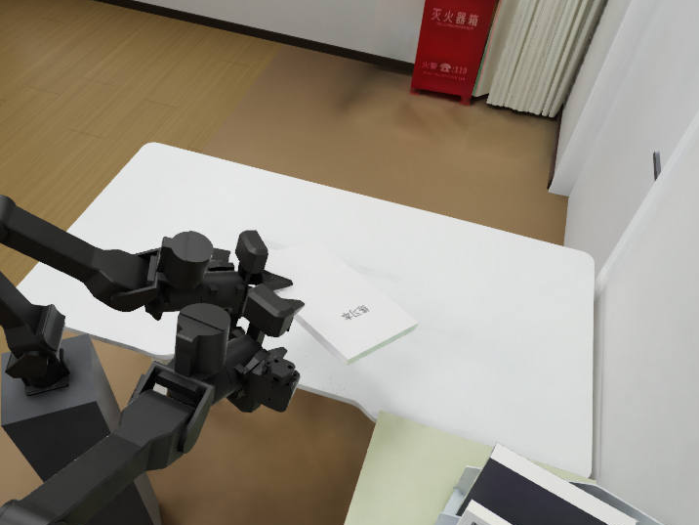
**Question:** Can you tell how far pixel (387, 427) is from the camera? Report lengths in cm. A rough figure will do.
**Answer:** 106

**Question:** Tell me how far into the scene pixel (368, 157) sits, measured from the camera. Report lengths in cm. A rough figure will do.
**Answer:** 273

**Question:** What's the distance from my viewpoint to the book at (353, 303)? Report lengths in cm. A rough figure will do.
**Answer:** 97

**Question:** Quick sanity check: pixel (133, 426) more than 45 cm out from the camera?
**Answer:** yep

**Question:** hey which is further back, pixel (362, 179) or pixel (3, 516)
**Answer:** pixel (362, 179)

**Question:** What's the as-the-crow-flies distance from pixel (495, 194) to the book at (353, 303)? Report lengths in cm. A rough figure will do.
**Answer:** 182

